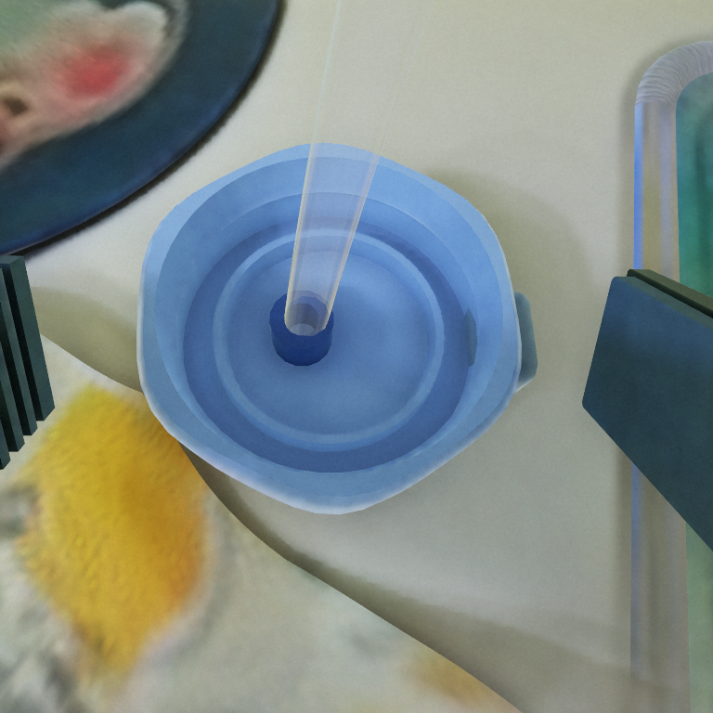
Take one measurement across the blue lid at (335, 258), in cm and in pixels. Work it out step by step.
Actual span ≈ 5.8 cm
Endpoints: (137, 322), (481, 213)
Apparent span = √((481 - 137)² + (322 - 213)²) = 361 px
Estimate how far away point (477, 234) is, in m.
0.093
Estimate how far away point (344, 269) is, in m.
0.108
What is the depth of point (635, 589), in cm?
11.4
